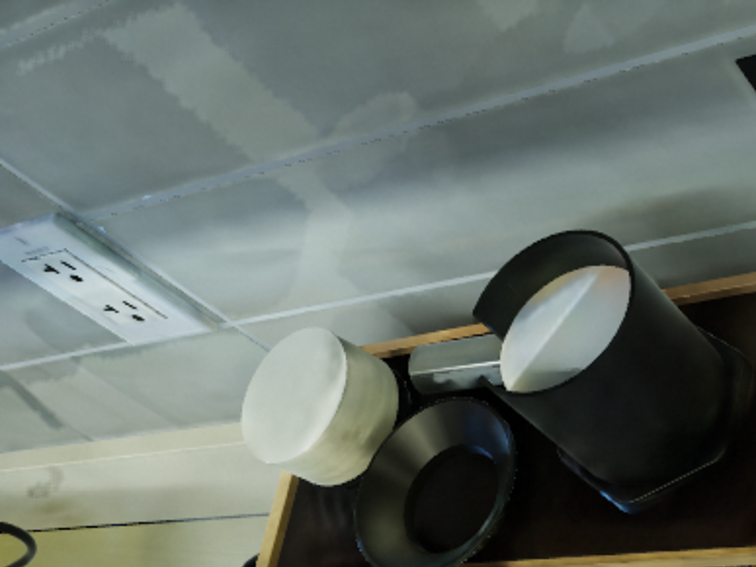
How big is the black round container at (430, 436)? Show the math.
Physical span ≈ 8.0 cm
Opposite edges: (367, 559), (505, 421)
Span in the image = √((505 − 367)² + (559 − 421)²) = 195 px
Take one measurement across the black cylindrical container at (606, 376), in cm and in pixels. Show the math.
Physical span ≈ 6.5 cm
Opposite edges: (550, 439), (672, 303)
Span in the image = √((672 − 550)² + (439 − 303)²) = 183 px
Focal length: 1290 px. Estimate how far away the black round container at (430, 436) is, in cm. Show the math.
Distance = focal length × physical span / span in the image = 1290 × 8.0 / 195 = 52.9 cm
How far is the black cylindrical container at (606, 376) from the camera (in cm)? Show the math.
Distance = focal length × physical span / span in the image = 1290 × 6.5 / 183 = 45.8 cm
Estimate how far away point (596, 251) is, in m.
0.465
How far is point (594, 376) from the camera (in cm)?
42.5
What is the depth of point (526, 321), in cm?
47.8
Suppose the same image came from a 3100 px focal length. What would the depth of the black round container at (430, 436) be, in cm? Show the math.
Distance = focal length × physical span / span in the image = 3100 × 8.0 / 195 = 127.2 cm
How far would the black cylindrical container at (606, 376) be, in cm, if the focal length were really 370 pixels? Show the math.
Distance = focal length × physical span / span in the image = 370 × 6.5 / 183 = 13.1 cm
